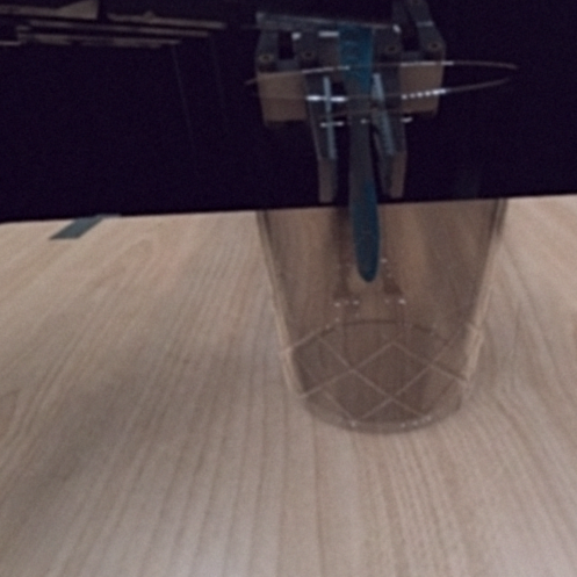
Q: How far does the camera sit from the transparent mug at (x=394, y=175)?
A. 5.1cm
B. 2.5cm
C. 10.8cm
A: C
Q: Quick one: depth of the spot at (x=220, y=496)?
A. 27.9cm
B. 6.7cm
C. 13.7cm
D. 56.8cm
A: C
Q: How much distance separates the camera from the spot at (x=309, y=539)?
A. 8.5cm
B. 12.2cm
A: B
